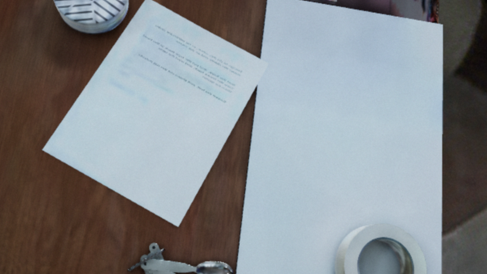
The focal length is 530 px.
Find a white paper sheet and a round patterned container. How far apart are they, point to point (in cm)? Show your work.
White paper sheet: pixel (155, 104), depth: about 77.1 cm
Round patterned container: pixel (92, 31), depth: about 77.8 cm
Gap in the image plane: about 14.3 cm
Depth gap = 77.8 - 77.1 = 0.7 cm
Total distance = sqrt(gap in the image plane^2 + depth gap^2) = sqrt(14.3^2 + 0.7^2) = 14.3 cm
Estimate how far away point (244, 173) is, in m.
0.76
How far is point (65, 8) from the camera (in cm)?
75.3
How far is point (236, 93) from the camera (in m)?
0.79
